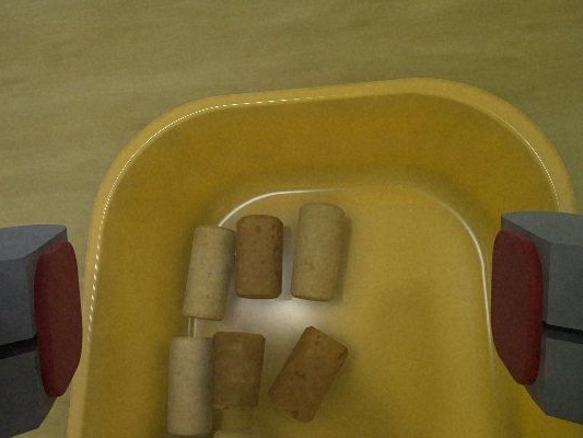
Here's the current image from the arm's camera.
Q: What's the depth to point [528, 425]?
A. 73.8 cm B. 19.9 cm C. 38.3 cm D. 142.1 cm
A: B
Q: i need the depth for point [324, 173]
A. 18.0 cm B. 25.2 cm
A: B
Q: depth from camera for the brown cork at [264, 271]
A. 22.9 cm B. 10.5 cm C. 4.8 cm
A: A
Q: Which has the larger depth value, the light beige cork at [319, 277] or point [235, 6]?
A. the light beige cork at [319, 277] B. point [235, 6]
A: B
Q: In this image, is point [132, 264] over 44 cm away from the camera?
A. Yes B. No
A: B
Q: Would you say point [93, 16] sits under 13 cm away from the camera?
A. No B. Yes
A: A
